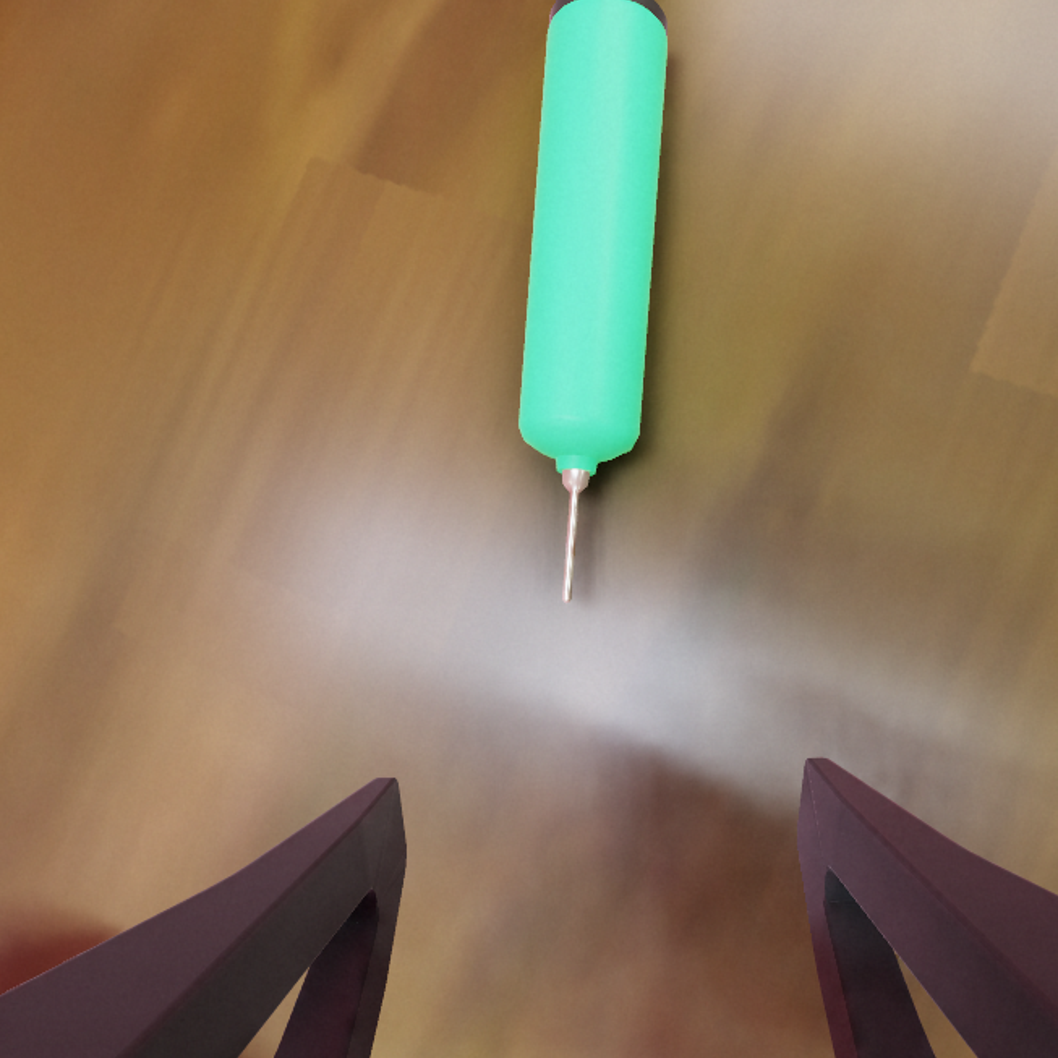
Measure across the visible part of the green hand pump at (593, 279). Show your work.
Actual span ≈ 2.8 cm
Edge pixels: (530, 275), (649, 283)
Span in pixels = √((649 − 530)² + (283 − 275)²) = 119 px
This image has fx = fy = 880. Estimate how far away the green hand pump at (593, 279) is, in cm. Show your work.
Distance from the camera = focal length × actual span ÷ span in pixels = 880 × 2.8 ÷ 119 = 20.7 cm
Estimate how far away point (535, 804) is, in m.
0.22
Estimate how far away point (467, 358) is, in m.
0.23
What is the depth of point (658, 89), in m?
0.21
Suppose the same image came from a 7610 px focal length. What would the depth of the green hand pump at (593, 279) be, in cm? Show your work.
Distance from the camera = focal length × actual span ÷ span in pixels = 7610 × 2.8 ÷ 119 = 179.1 cm
